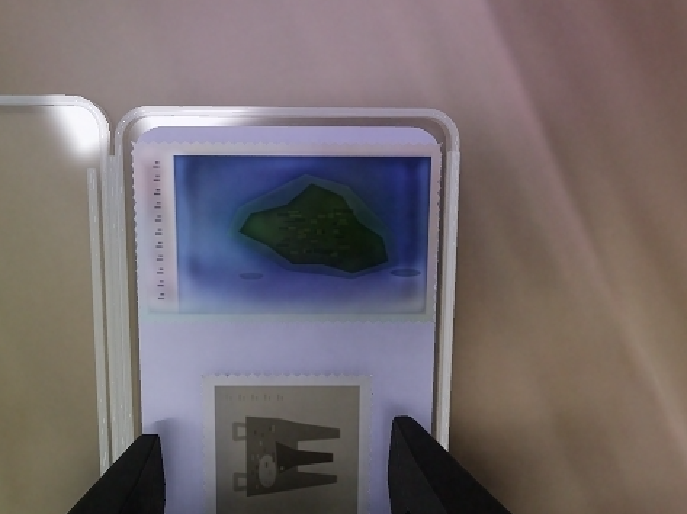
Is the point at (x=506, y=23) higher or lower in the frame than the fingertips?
higher
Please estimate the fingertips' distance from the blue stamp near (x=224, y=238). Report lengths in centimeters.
4 centimetres
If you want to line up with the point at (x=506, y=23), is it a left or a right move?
right
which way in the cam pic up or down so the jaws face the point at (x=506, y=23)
up
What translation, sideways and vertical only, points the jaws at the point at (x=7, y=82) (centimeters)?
4 centimetres to the left, then 5 centimetres up
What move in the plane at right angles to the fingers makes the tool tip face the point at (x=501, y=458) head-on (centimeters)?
4 centimetres to the right, then 1 centimetre down
